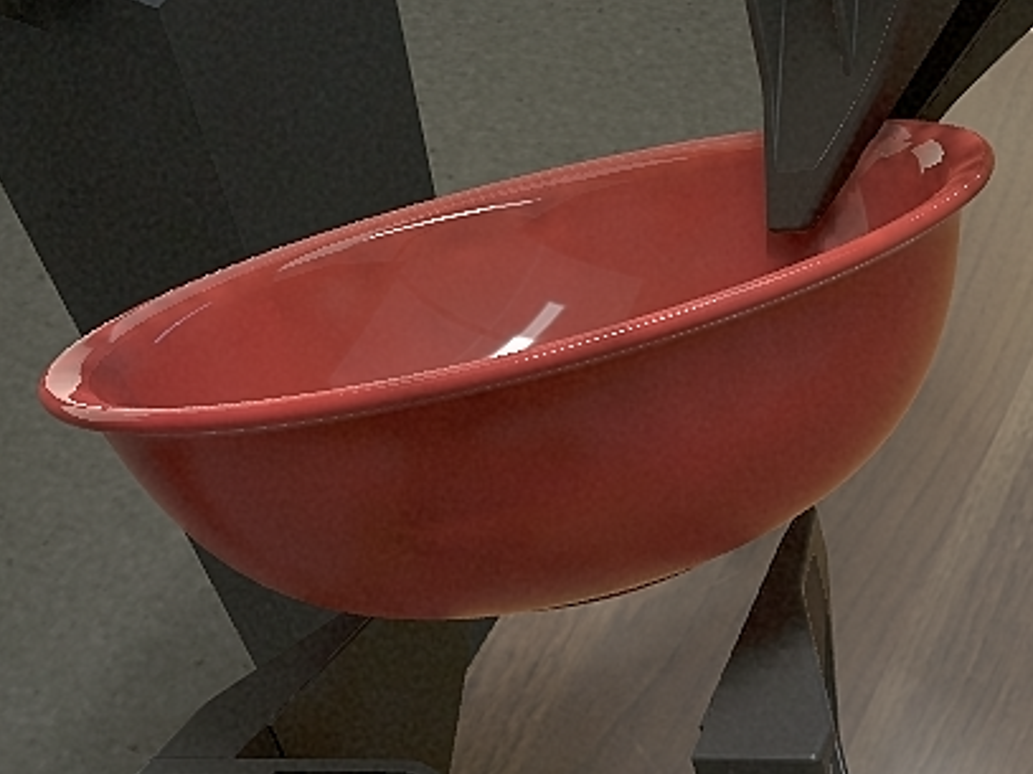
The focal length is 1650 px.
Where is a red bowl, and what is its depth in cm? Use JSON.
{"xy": [564, 364], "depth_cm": 20.9}
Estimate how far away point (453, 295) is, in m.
0.351
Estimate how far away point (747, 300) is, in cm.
21.5
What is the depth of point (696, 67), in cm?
180.3
